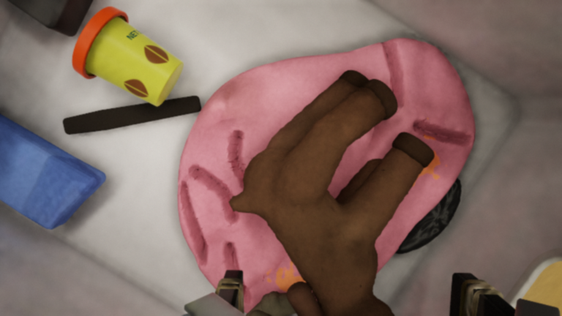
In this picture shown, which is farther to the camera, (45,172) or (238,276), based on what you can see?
(45,172)

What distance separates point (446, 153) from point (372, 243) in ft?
0.292

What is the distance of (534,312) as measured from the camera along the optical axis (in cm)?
9.8

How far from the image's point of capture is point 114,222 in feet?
0.927

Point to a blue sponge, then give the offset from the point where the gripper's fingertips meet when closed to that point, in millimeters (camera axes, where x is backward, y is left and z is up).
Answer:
[34, 192], offset (-97, 202, 30)

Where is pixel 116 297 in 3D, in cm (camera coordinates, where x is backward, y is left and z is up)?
(-25.9, 11.7, -9.9)

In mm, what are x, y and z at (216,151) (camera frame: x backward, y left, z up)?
(-254, 45, 4)

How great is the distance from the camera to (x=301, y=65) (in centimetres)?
25.4

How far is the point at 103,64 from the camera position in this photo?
0.230 m

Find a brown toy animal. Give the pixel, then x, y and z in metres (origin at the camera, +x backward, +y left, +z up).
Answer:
[294, 194], at (-0.204, -0.008, -0.021)

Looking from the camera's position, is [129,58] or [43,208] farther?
[43,208]

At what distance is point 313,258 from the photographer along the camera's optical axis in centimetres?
21.2

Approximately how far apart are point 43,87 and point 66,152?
0.170 feet

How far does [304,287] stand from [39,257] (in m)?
0.183

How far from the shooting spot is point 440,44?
0.260 metres

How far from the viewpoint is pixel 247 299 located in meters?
0.269

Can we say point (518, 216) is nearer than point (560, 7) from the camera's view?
No

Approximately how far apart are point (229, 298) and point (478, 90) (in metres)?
0.242

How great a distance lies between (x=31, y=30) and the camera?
0.885ft

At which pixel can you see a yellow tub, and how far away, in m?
(133, 62), 0.231 m
